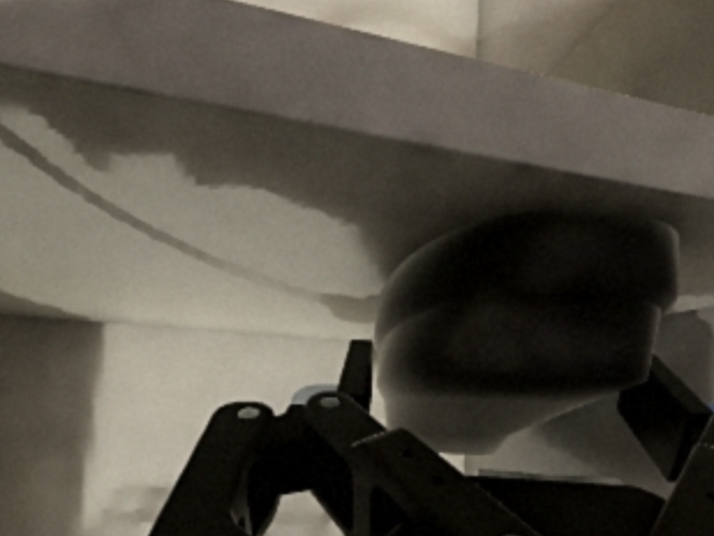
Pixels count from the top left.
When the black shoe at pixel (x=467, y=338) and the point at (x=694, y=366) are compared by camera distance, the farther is the point at (x=694, y=366).
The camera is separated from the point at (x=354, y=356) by 14.3 cm.
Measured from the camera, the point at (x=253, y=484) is 11.0 cm away.
